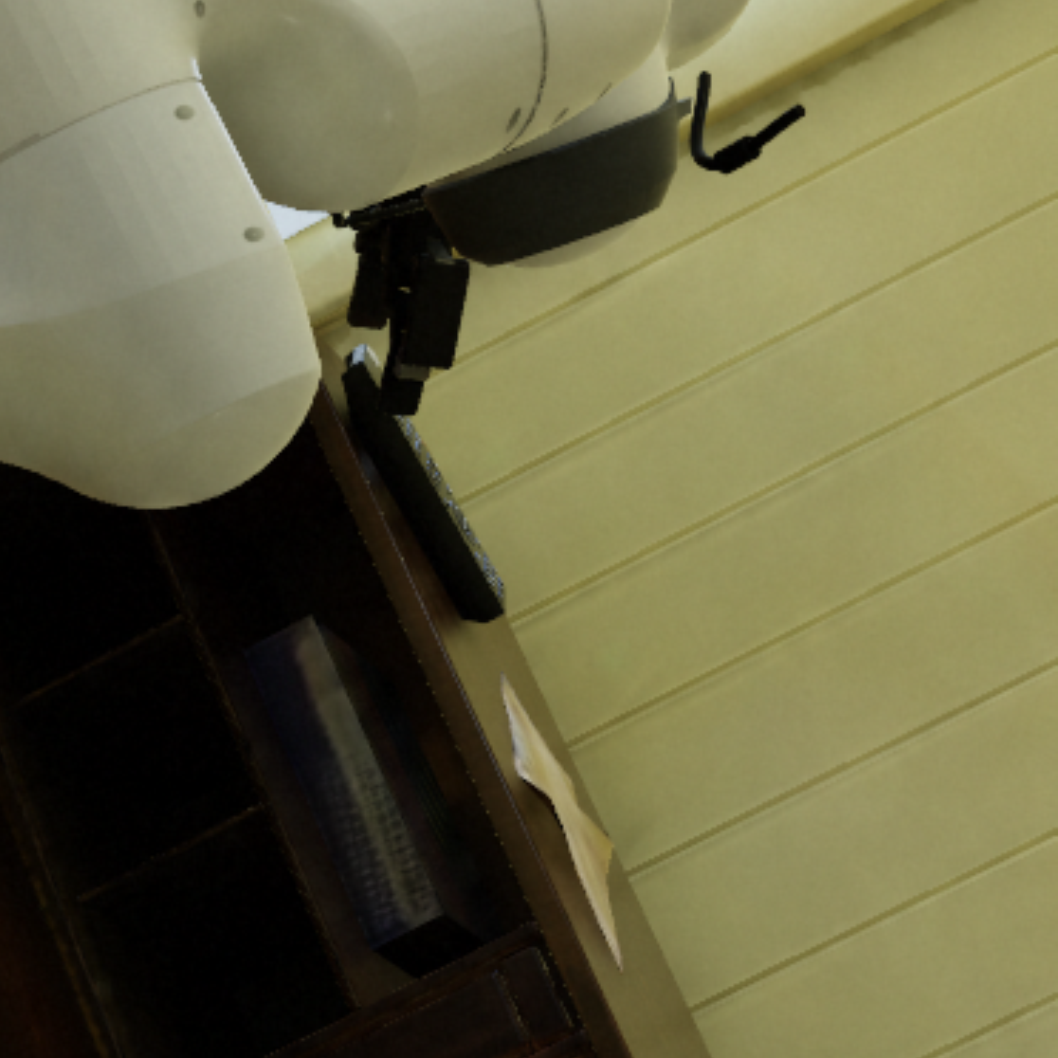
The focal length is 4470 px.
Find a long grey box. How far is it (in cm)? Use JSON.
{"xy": [345, 715], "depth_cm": 242.0}
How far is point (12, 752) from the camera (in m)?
2.38
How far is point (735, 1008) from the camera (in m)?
2.51
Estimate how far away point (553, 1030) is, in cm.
223.8
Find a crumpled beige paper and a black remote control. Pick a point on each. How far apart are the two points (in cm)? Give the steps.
Crumpled beige paper: at (547, 789), depth ~ 237.1 cm
Black remote control: at (453, 567), depth ~ 241.2 cm
Difference across the image ~ 12.4 cm
Depth difference = 241.2 - 237.1 = 4.1 cm
Straight-line distance = sqrt(difference across the image**2 + depth difference**2) = sqrt(12.4**2 + 4.1**2) = 13.1 cm
